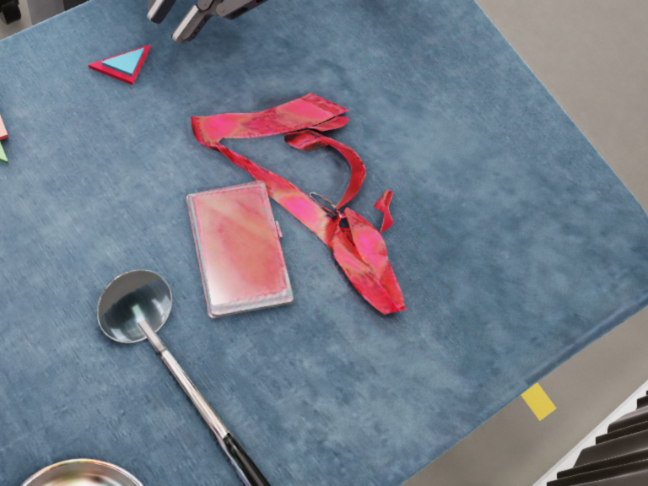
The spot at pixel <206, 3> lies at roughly 0.81 m from the camera.
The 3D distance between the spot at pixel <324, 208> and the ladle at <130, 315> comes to 0.22 m.
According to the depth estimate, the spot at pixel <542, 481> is 1.44 m from the camera.
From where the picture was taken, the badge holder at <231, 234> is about 0.86 m away.
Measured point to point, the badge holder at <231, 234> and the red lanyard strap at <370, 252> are 0.14 m apart.
